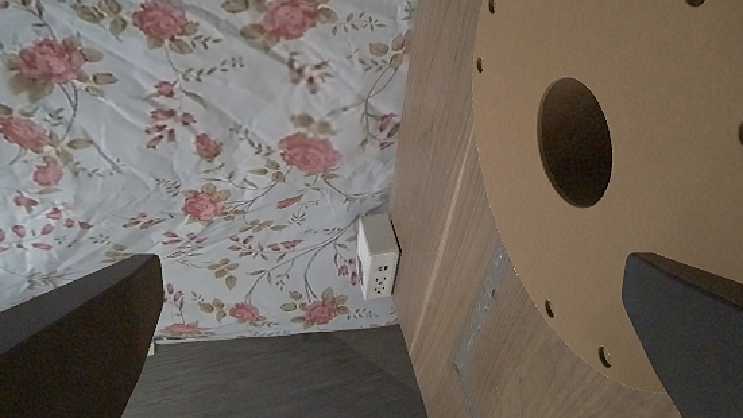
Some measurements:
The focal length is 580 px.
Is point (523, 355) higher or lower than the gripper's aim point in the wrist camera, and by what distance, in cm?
Down by 24.4 cm
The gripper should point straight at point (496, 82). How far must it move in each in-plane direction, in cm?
Right by 6.8 cm, up by 0.2 cm
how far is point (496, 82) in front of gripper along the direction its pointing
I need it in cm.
20.1 cm
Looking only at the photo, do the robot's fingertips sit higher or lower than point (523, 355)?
Higher
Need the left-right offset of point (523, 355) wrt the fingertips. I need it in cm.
Right by 13.4 cm
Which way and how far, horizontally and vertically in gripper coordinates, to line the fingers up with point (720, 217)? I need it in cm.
Right by 10.1 cm, down by 1.3 cm
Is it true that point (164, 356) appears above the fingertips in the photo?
No
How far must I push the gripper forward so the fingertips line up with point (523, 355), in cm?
31.5 cm
